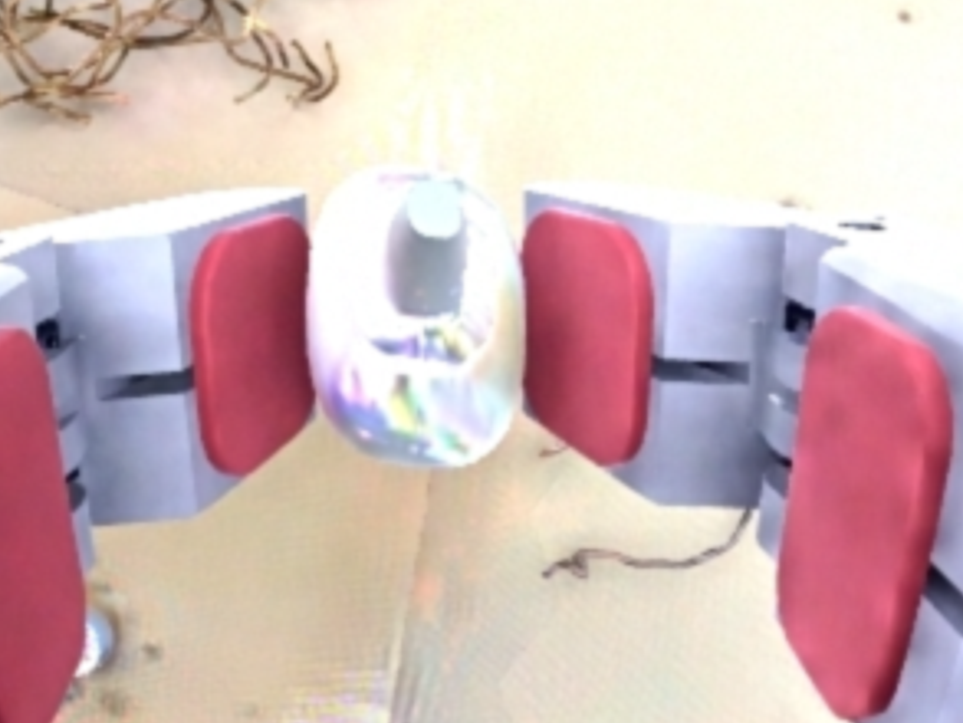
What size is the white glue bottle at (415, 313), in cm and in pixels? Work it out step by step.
Physical size ≈ 3.8 cm
Endpoints: (415, 167), (415, 466)
Size in pixels = 466 - 167 = 299 px
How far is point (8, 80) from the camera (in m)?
0.228
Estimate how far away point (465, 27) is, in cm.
23.1
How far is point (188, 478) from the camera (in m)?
0.106
